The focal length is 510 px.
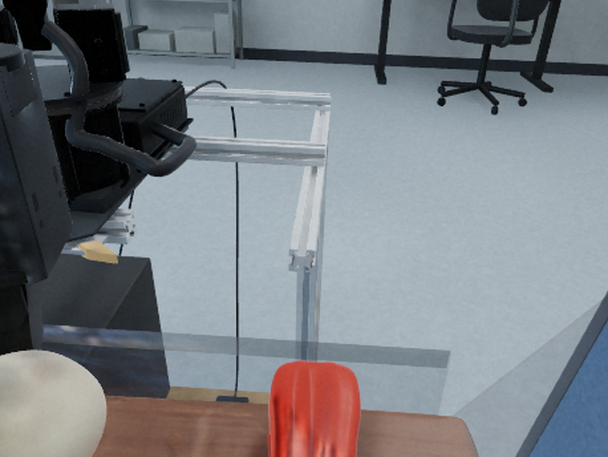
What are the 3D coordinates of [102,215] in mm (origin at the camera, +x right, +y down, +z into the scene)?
(-143, -8, 366)

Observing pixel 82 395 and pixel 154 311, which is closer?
pixel 82 395

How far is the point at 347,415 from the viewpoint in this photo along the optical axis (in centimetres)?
20.0

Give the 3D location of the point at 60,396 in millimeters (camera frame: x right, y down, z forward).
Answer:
(-68, 47, 141)

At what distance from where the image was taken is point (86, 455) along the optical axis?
0.147 meters

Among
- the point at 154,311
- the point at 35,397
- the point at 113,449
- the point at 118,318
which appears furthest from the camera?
the point at 154,311

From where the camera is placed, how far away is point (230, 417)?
243 mm

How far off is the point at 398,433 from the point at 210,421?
0.295ft

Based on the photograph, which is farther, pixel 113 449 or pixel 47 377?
pixel 113 449

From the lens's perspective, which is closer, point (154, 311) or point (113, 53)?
point (113, 53)

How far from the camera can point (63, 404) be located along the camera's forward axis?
0.459ft

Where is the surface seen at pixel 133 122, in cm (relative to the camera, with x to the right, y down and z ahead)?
(-13.5, -8.2, 41.1)

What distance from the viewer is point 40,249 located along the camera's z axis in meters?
0.115

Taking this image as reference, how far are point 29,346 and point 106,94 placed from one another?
0.765ft

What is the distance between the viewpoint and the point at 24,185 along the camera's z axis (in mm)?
108

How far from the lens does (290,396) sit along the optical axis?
0.205m

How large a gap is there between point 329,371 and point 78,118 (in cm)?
24.1

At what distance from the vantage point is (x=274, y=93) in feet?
2.347

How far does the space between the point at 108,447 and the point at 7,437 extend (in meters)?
0.107

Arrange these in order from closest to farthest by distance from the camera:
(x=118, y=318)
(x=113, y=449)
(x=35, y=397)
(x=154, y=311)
(x=35, y=397)
(x=113, y=449)
(x=118, y=318)
(x=154, y=311)

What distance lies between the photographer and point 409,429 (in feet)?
0.783

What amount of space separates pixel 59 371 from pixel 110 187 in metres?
0.255

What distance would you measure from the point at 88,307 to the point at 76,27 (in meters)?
0.469
